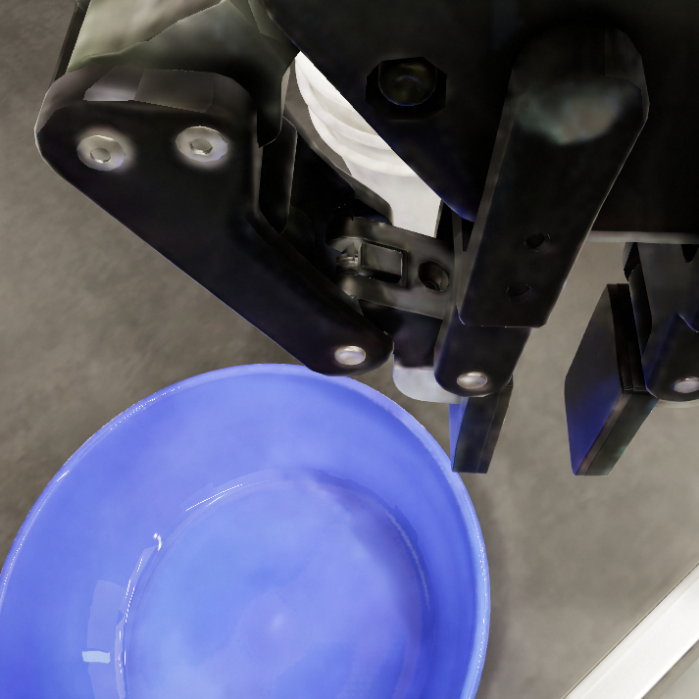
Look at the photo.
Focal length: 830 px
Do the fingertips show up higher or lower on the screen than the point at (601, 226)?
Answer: lower
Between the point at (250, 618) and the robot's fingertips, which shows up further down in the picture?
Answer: the point at (250, 618)
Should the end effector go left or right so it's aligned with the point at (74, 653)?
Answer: left
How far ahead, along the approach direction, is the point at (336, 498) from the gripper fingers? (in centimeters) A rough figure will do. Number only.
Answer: 11
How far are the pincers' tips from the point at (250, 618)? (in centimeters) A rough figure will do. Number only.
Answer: 13
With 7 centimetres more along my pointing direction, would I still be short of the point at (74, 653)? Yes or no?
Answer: yes
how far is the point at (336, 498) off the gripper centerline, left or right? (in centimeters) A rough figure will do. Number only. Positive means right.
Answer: -4
